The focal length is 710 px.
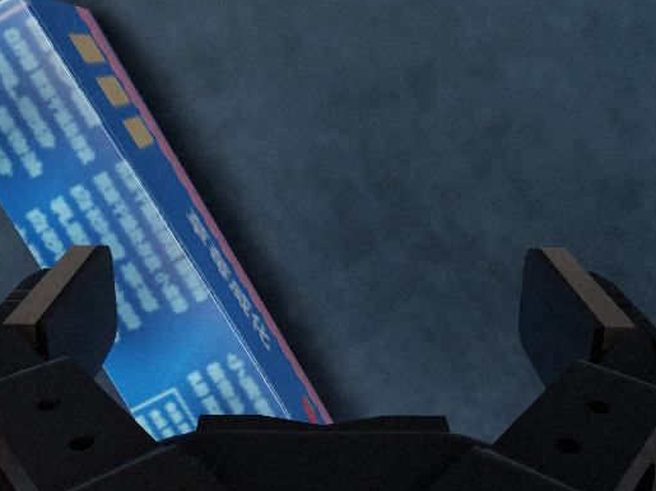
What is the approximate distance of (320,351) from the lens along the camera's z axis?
0.276 meters

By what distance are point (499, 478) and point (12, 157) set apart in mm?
180

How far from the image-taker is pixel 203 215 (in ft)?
0.819

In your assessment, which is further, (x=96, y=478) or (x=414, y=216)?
(x=414, y=216)

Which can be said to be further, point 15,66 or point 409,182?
point 409,182

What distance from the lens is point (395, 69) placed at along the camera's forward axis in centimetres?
25.1

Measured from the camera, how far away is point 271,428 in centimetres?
8.9

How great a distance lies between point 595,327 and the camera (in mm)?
112

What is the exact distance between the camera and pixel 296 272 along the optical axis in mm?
268

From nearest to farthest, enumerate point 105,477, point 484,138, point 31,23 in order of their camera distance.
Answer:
point 105,477, point 31,23, point 484,138

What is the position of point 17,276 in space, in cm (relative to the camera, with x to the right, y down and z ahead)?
(-11.7, 1.2, 26.7)

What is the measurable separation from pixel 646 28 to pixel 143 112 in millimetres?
178

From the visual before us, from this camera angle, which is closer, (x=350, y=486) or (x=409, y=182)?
(x=350, y=486)

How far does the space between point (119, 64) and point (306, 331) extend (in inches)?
4.68

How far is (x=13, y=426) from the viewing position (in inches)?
3.01

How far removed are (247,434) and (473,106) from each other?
0.193m

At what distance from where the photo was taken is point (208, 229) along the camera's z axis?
0.247 m

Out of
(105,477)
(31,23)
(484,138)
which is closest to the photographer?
(105,477)

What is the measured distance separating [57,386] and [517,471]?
0.052 meters

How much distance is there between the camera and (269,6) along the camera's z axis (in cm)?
24.5

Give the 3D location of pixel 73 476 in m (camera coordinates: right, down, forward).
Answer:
(-0.024, 0.022, 0.069)

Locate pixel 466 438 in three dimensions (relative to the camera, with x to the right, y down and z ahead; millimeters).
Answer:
(16, 23, 86)

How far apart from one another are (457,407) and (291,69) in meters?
0.145
